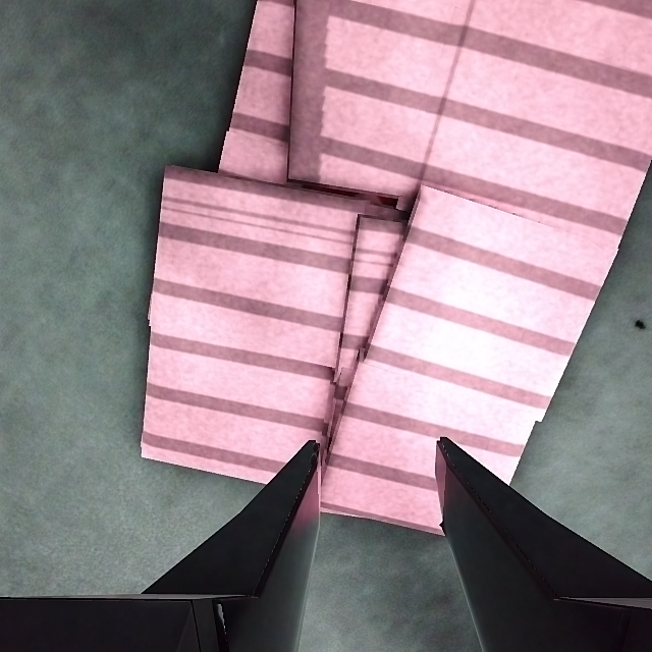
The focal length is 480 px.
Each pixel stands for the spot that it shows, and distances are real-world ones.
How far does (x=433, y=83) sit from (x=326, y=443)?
161 millimetres

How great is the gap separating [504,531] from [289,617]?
0.041 metres

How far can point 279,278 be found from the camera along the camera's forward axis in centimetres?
21.1

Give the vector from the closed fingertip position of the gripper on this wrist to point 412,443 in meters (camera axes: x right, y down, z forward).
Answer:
(0.026, 0.019, 0.094)

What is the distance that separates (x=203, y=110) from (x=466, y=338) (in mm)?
157

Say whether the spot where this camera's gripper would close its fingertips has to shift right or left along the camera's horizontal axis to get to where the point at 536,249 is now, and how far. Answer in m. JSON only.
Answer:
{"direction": "right", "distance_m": 0.073}

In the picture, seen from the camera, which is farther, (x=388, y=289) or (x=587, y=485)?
(x=587, y=485)

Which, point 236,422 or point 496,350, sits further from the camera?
point 236,422

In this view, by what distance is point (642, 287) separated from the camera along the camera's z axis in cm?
21.3

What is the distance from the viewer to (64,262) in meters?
0.242

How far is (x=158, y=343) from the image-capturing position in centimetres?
22.7

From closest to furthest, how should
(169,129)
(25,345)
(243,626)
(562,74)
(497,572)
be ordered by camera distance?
(243,626) → (497,572) → (562,74) → (169,129) → (25,345)

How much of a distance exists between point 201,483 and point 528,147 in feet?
0.745

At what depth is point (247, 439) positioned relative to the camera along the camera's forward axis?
0.231 m

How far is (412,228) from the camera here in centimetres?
19.3

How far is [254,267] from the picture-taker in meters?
0.212

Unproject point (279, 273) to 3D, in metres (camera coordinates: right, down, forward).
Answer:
(-0.020, -0.023, 0.211)

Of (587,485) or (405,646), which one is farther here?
(405,646)

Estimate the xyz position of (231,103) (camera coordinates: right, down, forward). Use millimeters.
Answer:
(-43, -101, 217)

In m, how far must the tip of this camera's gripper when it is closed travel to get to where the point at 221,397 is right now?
0.123

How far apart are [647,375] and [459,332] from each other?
3.75 inches

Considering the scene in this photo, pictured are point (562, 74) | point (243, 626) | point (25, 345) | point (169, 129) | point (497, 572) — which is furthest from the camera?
point (25, 345)

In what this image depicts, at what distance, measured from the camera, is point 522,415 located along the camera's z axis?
8.45 inches

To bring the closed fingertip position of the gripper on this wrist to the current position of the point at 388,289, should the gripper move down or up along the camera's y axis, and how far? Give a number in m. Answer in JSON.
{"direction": "up", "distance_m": 0.049}

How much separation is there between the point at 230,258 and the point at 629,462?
0.697ft

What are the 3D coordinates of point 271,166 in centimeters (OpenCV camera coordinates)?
(-2.4, -6.9, 20.8)

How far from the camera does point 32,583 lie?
0.288 meters
